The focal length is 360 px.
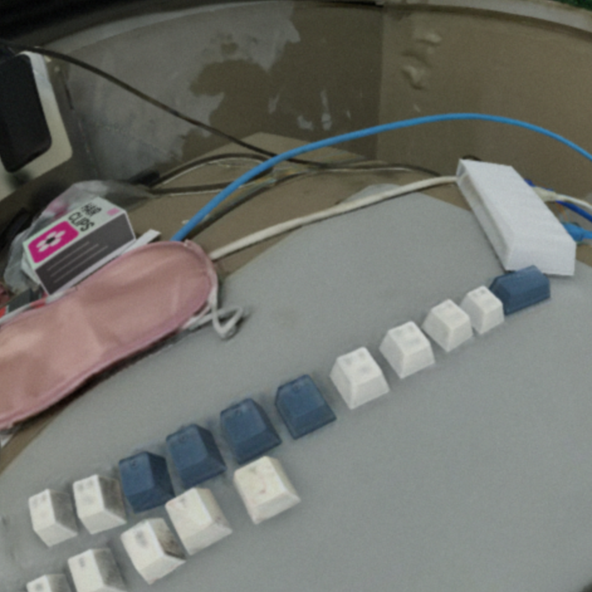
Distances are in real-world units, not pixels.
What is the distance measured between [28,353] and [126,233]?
102 mm

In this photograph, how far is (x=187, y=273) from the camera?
0.596 ft

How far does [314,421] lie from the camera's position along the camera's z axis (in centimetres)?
12.1

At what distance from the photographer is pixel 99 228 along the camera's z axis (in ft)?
0.674

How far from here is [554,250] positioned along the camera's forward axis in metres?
0.165

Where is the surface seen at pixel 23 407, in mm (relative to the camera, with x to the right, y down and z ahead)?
(-132, 48, 130)

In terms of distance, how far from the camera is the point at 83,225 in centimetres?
20.9

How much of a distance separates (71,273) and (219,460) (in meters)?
0.166

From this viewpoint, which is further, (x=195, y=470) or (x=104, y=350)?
(x=104, y=350)

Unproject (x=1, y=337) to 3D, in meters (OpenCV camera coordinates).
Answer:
(-0.180, 0.020, 0.164)

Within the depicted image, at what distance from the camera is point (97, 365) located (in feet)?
0.473

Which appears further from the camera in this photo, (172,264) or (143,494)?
(172,264)

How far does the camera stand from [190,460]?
0.356ft

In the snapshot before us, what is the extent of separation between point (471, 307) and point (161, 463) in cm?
14.7

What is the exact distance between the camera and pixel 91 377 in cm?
14.2

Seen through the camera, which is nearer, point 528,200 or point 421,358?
point 421,358

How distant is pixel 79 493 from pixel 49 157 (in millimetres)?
236
